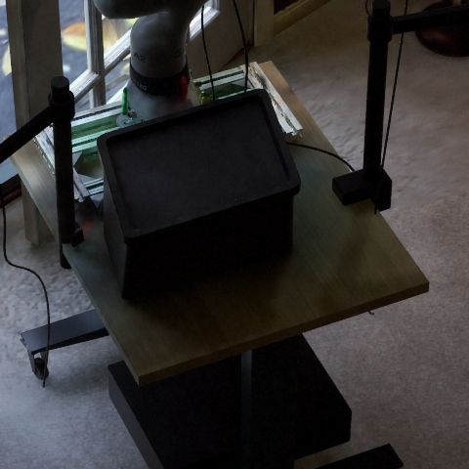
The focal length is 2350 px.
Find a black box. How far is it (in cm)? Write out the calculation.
Pixel: (238, 165)
Edge pixels: (103, 220), (294, 164)
Size in the image = √((294 − 103)² + (220 − 164)²) = 199 px
Physical size ≈ 39.2 cm
Distance from the camera = focal length × physical size ÷ size in the image = 2350 × 39.2 ÷ 199 = 462.9 cm
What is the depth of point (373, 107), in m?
4.597
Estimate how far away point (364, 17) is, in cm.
624.8
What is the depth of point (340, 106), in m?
5.990
